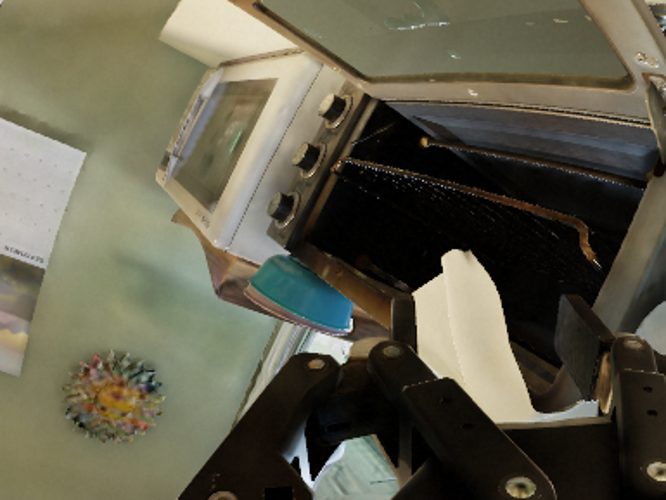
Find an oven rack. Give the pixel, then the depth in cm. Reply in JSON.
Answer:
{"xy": [582, 239], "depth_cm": 21.9}

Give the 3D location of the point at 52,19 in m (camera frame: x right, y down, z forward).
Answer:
(-0.666, -0.541, 0.930)

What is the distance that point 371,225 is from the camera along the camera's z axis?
0.525 metres

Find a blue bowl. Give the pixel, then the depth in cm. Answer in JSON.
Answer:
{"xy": [286, 284], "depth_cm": 44.9}

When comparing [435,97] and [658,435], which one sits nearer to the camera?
[658,435]

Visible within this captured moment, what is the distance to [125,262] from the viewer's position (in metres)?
1.173

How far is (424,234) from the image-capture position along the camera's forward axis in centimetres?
55.8

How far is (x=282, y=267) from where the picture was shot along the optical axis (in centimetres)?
45.9

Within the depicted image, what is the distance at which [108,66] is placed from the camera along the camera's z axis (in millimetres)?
1026

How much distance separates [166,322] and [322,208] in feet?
3.007

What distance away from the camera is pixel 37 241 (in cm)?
104.1

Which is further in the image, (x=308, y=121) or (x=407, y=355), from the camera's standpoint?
(x=308, y=121)

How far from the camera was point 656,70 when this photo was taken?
0.176 metres

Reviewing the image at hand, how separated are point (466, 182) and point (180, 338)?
3.239 feet

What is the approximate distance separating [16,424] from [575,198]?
4.684ft

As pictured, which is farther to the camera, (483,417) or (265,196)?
(265,196)

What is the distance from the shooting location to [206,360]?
134.6 centimetres

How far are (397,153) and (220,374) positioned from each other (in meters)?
1.059

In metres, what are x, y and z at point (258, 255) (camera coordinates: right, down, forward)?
(-0.099, 0.006, 0.646)
